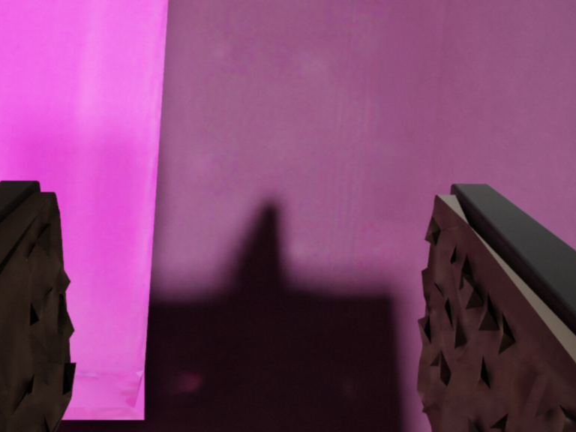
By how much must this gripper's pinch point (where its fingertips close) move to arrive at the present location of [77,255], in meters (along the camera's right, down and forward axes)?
(-0.042, 0.000, 0.080)

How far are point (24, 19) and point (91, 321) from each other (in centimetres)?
6.9

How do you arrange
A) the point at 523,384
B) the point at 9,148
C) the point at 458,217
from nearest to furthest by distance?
the point at 523,384
the point at 458,217
the point at 9,148

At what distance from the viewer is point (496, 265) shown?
5.9 cm

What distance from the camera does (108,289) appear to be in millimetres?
163

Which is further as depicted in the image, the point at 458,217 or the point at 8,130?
the point at 8,130

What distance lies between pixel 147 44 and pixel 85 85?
1.8 centimetres

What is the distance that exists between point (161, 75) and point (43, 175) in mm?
37

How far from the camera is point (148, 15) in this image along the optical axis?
0.574 ft

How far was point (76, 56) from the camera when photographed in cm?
16.7

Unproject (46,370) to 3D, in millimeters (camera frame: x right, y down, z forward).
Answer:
(-23, 15, 71)

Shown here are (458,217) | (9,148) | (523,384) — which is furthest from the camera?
(9,148)

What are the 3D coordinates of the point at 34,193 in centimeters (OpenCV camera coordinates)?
(-2.6, -0.2, 7.6)

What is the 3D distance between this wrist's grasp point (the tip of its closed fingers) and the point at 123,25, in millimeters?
110

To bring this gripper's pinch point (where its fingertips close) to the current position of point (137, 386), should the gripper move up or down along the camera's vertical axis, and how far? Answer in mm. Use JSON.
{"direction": "down", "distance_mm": 28}

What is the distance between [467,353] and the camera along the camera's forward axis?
0.209 ft

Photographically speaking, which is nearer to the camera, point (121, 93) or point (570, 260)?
point (570, 260)

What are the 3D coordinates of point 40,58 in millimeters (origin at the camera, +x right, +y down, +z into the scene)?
(-55, -35, 164)

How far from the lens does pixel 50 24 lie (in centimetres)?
16.6

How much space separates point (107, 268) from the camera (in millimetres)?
164

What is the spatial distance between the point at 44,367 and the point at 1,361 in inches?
0.43

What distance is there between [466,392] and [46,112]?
0.414ft

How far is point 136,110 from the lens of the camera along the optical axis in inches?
6.73

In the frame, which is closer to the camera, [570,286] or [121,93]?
[570,286]

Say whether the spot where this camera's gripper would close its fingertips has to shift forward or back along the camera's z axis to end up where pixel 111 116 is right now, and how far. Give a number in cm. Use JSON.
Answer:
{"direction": "forward", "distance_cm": 8.7}

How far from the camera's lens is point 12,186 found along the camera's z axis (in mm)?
75
